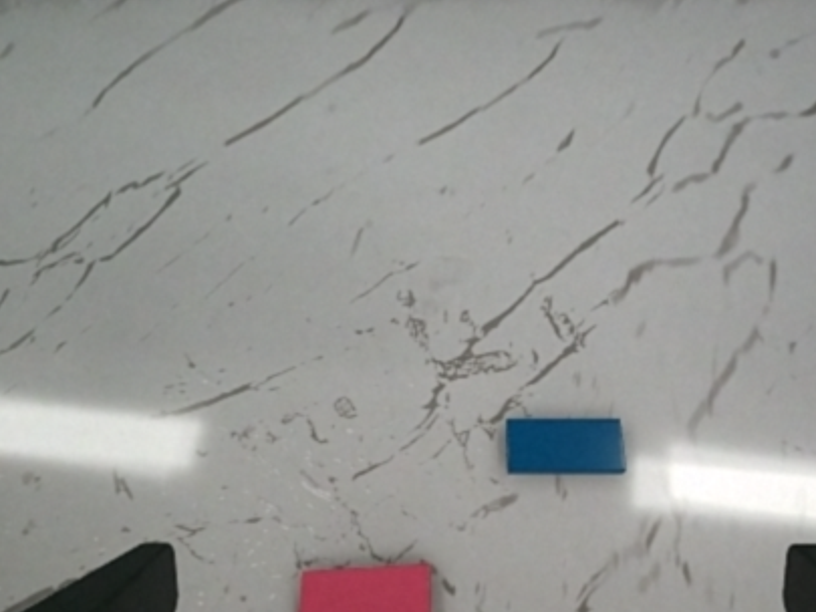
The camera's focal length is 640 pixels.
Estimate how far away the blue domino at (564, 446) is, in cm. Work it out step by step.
True span ≈ 4.4 cm
Edges: (506, 446), (624, 446)
Apparent span = 624 − 506 = 118 px
Distance from the camera = focal length × true span ÷ apparent span = 640 × 4.4 ÷ 118 = 23.9 cm
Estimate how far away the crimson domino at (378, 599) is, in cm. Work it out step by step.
True span ≈ 4.3 cm
Edges: (300, 604), (431, 597)
Apparent span = √((431 − 300)² + (604 − 597)²) = 131 px
Distance from the camera = focal length × true span ÷ apparent span = 640 × 4.3 ÷ 131 = 21.0 cm
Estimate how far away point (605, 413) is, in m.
0.25
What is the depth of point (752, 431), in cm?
24.6
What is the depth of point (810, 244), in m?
0.29
